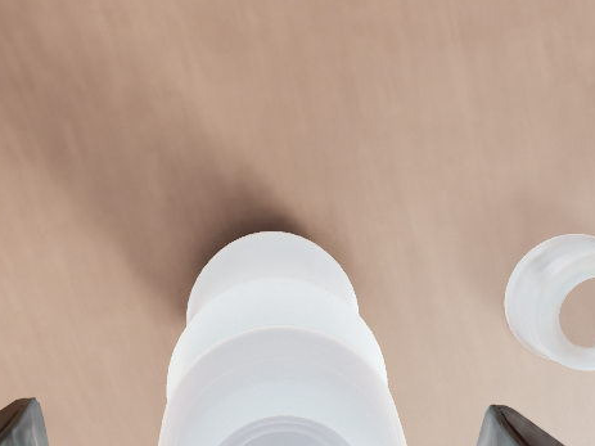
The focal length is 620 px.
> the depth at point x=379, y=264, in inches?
8.2 inches
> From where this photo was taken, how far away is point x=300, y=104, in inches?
7.8 inches
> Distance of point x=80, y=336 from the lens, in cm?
20.6 centimeters
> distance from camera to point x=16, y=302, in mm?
203 millimeters
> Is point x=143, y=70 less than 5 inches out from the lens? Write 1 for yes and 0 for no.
0
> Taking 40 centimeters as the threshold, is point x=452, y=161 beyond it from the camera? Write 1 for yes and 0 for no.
0
